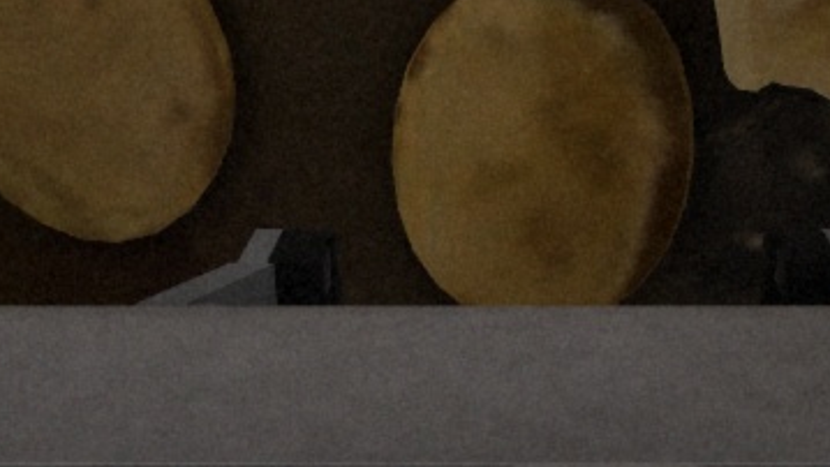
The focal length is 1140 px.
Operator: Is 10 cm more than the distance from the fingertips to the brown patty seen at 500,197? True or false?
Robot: True
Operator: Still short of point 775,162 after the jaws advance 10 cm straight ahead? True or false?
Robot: False
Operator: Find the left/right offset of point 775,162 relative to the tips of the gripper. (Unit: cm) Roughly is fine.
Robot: 6 cm to the right
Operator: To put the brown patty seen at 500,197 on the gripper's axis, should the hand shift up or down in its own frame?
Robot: Down
